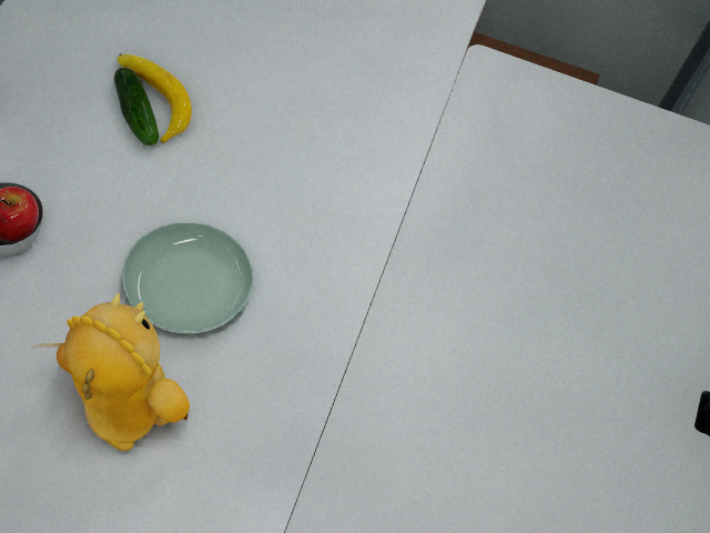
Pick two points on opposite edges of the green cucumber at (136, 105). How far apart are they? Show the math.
True size: about 5.1 cm
Edges: (120, 111), (149, 102)
Size in the image = sqrt((149 - 120)^2 + (111 - 102)^2) = 30 px
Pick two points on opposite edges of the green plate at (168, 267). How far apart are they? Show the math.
True size: about 19.9 cm
Edges: (122, 277), (254, 277)
Size in the image = 254 - 122 = 132 px
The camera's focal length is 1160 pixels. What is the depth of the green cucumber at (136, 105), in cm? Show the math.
Depth = focal length * true size / size in the image = 1160 * 5.1 / 30 = 197.2 cm
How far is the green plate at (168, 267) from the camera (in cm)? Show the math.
Depth = focal length * true size / size in the image = 1160 * 19.9 / 132 = 174.9 cm
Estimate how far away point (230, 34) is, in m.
2.091
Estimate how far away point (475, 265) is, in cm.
188.9
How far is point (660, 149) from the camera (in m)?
2.101
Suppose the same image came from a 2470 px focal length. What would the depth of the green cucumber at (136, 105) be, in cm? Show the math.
Depth = focal length * true size / size in the image = 2470 * 5.1 / 30 = 419.9 cm
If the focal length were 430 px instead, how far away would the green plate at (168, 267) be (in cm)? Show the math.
Depth = focal length * true size / size in the image = 430 * 19.9 / 132 = 64.8 cm
